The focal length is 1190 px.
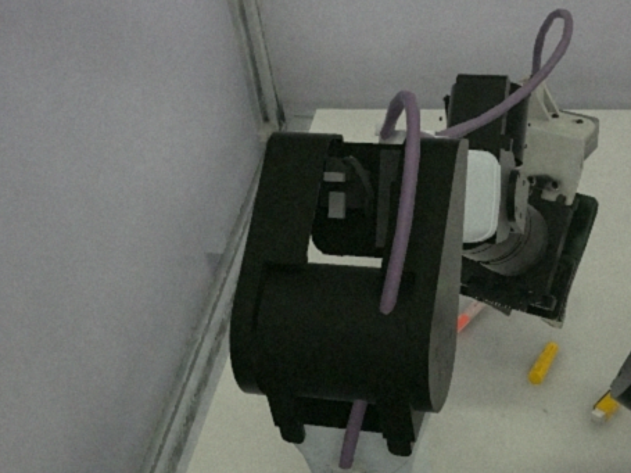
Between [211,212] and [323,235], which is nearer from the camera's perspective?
[323,235]

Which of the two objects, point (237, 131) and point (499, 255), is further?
point (237, 131)

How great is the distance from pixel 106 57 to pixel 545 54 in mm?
516

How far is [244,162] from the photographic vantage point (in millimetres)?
1379

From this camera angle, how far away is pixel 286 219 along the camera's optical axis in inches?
21.04

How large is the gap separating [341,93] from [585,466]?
602mm

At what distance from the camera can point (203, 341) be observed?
1.183 m

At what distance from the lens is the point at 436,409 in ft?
1.703

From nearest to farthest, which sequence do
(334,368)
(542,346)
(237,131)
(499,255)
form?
1. (334,368)
2. (499,255)
3. (542,346)
4. (237,131)

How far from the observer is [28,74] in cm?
88.9

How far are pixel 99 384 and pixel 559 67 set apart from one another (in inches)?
24.36

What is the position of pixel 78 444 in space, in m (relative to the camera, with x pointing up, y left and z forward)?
(-0.174, 0.198, 0.990)

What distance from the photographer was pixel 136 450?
3.633 ft

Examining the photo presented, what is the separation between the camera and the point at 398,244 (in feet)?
1.632

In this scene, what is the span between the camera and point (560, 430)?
96.5cm

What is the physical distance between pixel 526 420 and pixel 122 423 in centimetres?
36.3

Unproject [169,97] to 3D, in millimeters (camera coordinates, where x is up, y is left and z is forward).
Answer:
(135, 141, 1154)
